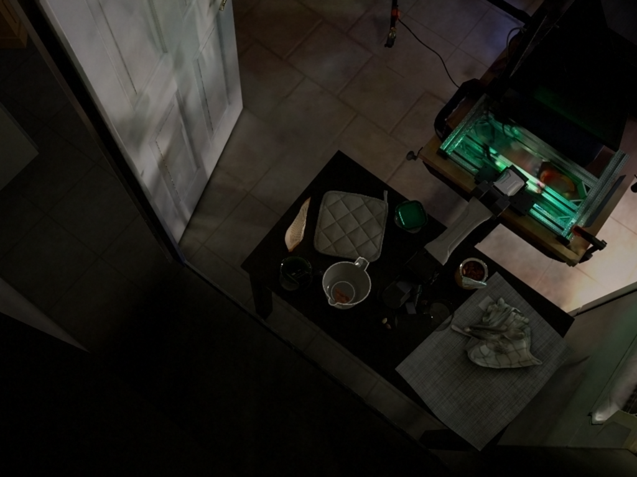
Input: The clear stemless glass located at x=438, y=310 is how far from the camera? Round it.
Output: 1.8 metres
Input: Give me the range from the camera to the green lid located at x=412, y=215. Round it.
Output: 1.9 metres
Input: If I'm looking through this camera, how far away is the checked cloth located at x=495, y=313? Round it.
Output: 1.8 metres
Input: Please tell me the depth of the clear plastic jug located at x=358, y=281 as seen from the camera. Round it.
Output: 1.8 metres
